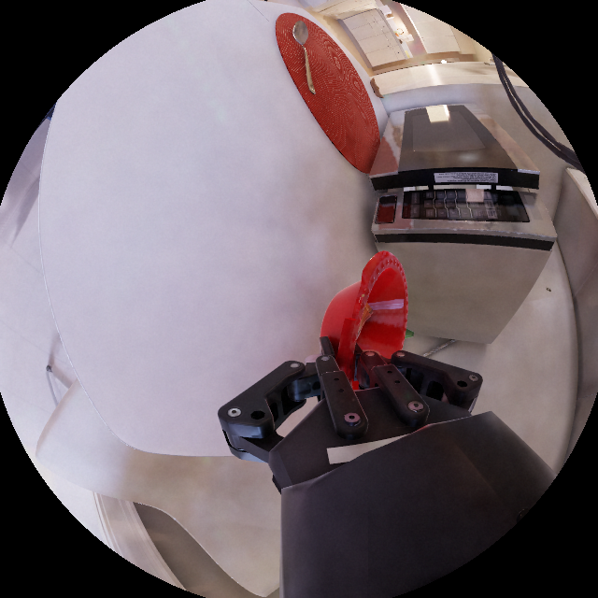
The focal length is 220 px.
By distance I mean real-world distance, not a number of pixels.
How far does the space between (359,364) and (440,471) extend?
10.7 cm

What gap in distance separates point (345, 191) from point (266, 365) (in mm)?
247

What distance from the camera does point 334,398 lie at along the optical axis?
79 mm

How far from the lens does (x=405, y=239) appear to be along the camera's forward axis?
272 mm

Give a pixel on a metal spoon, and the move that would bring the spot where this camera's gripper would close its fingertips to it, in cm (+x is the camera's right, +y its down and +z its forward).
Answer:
(306,59), offset (-1.8, -37.0, -0.5)

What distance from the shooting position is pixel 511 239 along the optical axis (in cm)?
16.8

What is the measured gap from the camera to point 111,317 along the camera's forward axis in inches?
3.42

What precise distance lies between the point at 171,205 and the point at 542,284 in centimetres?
98.9

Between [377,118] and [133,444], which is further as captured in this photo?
[377,118]

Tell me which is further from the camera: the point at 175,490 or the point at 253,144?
the point at 175,490

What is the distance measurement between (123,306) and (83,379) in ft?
0.17

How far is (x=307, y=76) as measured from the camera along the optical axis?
0.18 meters

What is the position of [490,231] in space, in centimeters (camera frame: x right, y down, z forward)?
(23.2, -8.2, 18.0)

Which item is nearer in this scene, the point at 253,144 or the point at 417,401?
the point at 417,401

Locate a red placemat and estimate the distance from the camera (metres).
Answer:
(346, 114), 0.262 metres

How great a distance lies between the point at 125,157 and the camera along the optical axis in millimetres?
76

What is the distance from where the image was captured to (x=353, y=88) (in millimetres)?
287

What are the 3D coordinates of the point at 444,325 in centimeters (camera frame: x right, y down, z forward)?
(37.3, 6.8, 46.4)

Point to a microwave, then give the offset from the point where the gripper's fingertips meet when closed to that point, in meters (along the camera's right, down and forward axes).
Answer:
(471, 232), offset (0.185, -0.122, 0.030)

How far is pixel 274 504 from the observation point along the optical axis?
1.164 ft
